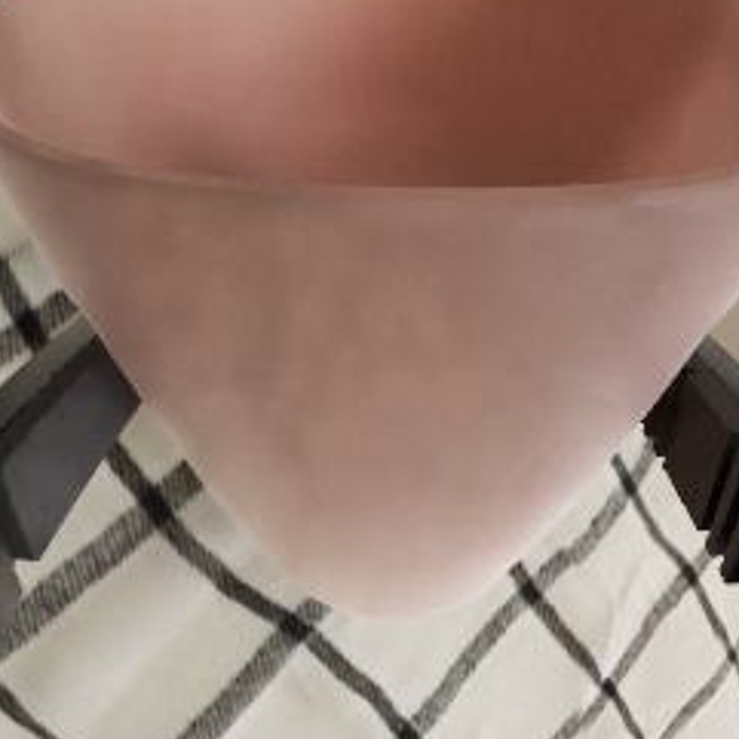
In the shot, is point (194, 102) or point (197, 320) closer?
point (197, 320)

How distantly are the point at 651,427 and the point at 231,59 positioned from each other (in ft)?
0.24

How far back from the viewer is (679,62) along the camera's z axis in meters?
0.07

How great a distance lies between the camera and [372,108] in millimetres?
98

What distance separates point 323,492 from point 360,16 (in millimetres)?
69

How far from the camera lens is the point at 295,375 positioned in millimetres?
37

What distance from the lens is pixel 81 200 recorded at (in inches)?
1.16

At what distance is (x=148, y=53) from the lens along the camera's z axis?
72 millimetres

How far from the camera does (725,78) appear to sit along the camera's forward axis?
0.06m

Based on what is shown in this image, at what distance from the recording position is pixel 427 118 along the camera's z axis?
99 mm

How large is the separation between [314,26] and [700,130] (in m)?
0.06

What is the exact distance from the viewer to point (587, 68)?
0.258 feet

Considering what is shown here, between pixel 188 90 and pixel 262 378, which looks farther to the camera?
pixel 188 90

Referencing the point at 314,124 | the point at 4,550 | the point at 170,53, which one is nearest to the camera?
the point at 4,550

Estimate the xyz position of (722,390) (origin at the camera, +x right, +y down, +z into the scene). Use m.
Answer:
(0.037, 0.002, 0.062)

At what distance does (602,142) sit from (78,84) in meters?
0.07

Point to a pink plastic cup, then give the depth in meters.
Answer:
(326, 118), 0.098 meters

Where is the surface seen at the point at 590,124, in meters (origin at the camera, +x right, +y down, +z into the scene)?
(0.031, -0.035, 0.083)
